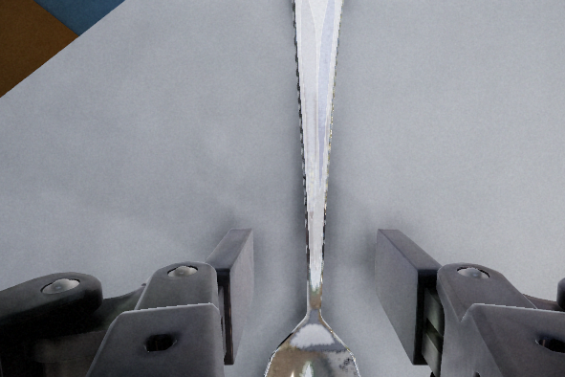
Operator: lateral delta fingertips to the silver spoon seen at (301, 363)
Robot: Left: 4mm
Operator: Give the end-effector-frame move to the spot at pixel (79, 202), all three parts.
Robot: Left: 78mm, up: 17mm and forward: 7mm
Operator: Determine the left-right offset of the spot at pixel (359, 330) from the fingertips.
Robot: Right: 17mm
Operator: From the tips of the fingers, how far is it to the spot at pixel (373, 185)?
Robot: 31mm
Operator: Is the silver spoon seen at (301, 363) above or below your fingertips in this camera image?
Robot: Below
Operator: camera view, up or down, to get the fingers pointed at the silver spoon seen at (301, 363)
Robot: Down
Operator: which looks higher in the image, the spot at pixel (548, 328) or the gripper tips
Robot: The gripper tips
